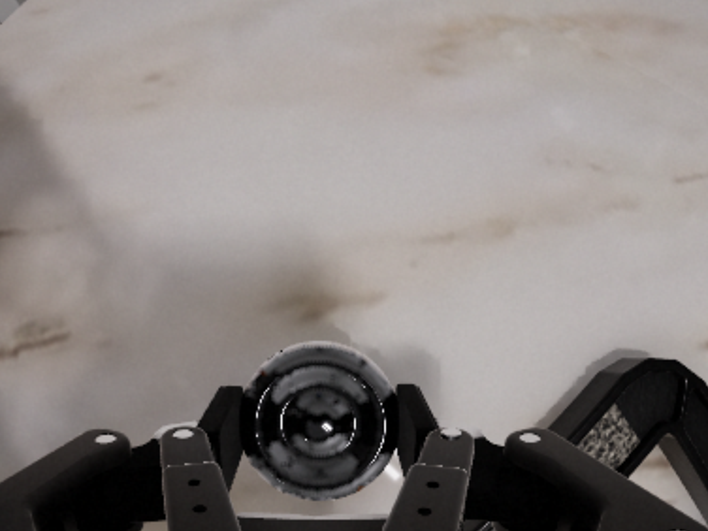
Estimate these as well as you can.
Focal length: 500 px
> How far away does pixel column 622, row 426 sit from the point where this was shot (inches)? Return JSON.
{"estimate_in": 7.4}
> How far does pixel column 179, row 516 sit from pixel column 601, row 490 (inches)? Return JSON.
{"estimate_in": 3.0}
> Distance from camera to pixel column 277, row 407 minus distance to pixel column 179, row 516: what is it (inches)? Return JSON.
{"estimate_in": 3.1}
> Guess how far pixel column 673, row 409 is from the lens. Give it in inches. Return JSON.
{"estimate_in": 7.5}
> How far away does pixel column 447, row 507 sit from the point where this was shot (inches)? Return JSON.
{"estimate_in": 3.0}
